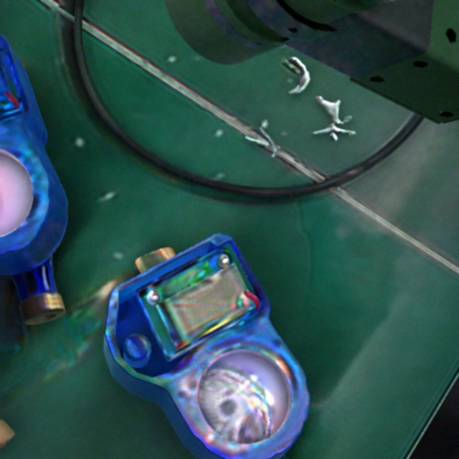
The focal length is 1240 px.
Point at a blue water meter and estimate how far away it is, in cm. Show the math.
Position in the image: (170, 348)
Edges: (136, 395), (273, 327)
Apparent size = √((273 - 136)² + (395 - 327)²) = 153 px
Actual size ≈ 10.4 cm
Distance = focal length · actual size / apparent size = 1240 · 10.4 / 153 = 84.3 cm
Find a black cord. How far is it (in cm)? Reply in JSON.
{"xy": [186, 176], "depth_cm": 90.5}
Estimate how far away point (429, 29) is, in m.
0.53
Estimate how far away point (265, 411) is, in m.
0.78
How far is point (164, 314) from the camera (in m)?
0.77
